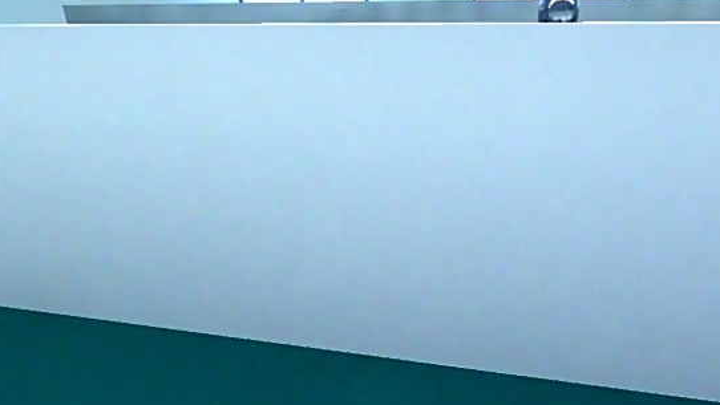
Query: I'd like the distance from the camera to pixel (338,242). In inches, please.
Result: 35.0
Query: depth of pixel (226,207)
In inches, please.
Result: 36.4
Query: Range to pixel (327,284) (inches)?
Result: 37.4
